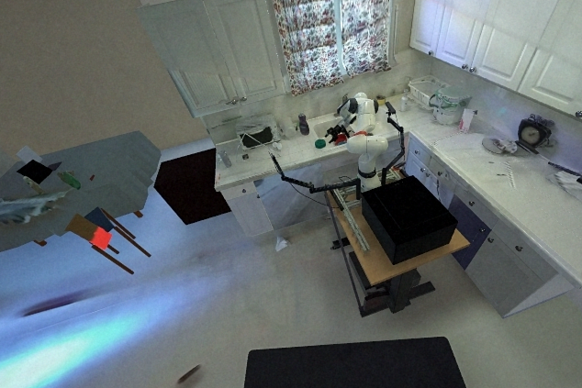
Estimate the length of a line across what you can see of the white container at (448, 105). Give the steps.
Physical span ~ 32.2 cm
Edge pixels: (439, 120), (457, 86)
Apparent span = sqrt((457 - 439)**2 + (120 - 86)**2) = 38 px
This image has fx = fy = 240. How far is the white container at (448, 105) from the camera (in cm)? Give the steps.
Depth = focal length * physical span / apparent span = 240 * 32.2 / 38 = 203.4 cm
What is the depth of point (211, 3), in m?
1.456
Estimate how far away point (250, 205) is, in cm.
220.3
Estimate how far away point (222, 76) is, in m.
1.731
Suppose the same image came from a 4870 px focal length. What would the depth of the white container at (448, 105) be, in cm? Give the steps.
Depth = focal length * physical span / apparent span = 4870 * 32.2 / 38 = 4126.7 cm
